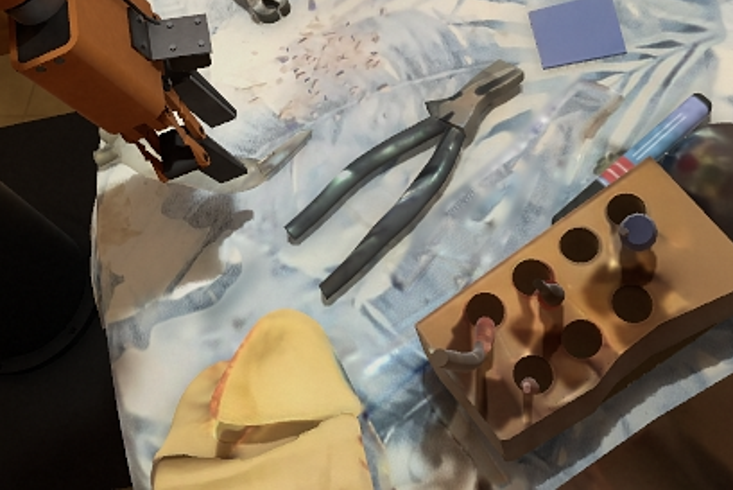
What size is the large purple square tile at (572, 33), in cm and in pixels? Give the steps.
Actual size: about 6.2 cm
Edges: (536, 43), (618, 22)
Size in the image = sqrt((618 - 536)^2 + (43 - 22)^2) = 85 px
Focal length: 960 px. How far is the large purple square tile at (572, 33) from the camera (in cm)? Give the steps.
Depth = focal length * actual size / size in the image = 960 * 6.2 / 85 = 70.0 cm
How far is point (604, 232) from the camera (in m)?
0.564
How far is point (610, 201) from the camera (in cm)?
57.6
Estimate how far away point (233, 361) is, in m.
0.590
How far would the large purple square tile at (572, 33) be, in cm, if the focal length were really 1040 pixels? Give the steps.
Depth = focal length * actual size / size in the image = 1040 * 6.2 / 85 = 75.9 cm
